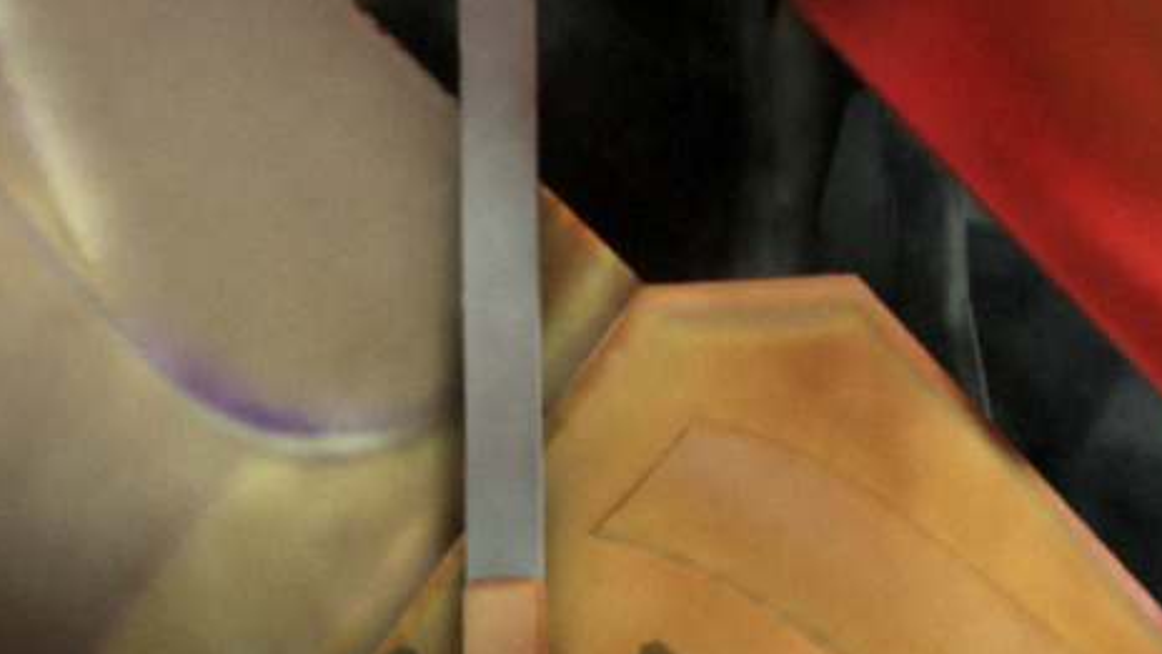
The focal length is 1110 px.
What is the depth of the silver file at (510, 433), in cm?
15.9
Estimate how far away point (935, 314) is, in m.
0.65
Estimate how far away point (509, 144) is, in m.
0.17
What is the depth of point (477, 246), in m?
0.17
